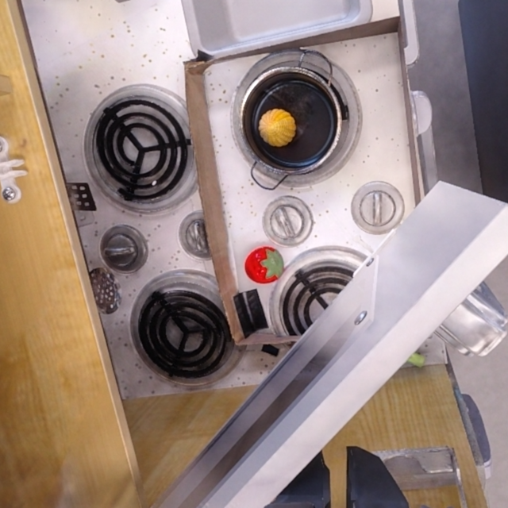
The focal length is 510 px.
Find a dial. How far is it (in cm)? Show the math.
Location: (371, 210)
Edges: (365, 221), (390, 196)
Size in pixels = sqrt((390 - 365)**2 + (221 - 196)**2) = 35 px
True size ~ 3.5 cm
Depth = focal length * true size / size in pixels = 510 * 3.5 / 35 = 51.0 cm
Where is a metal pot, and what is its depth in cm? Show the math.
Location: (273, 91)
Edges: (266, 73), (316, 167)
Size in pixels = sqrt((316 - 266)**2 + (167 - 73)**2) = 106 px
True size ~ 9.7 cm
Depth = focal length * true size / size in pixels = 510 * 9.7 / 106 = 46.7 cm
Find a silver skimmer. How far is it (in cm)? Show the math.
Location: (108, 276)
Edges: (100, 267), (112, 312)
Size in pixels = sqrt((112 - 100)**2 + (312 - 267)**2) = 47 px
True size ~ 4.6 cm
Depth = focal length * true size / size in pixels = 510 * 4.6 / 47 = 49.9 cm
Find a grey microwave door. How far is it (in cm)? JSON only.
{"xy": [383, 313], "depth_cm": 15.0}
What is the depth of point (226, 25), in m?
0.567
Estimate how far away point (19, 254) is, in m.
0.322
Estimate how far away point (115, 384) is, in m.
0.337
